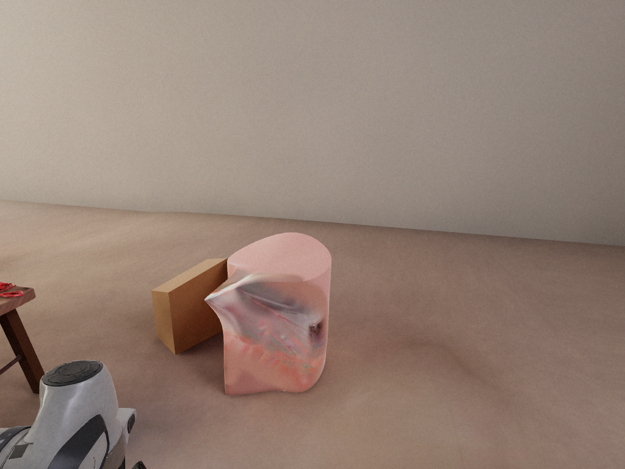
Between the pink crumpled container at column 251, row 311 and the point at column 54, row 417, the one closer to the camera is the point at column 54, row 417.
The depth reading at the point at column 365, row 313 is 134.5 centimetres.
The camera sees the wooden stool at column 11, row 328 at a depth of 82.6 centimetres.
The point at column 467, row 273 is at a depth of 174.3 centimetres.
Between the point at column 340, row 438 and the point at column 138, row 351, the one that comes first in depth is the point at column 340, row 438.
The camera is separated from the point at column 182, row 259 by 179.7 centimetres.
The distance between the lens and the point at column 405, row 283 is 161.0 centimetres.
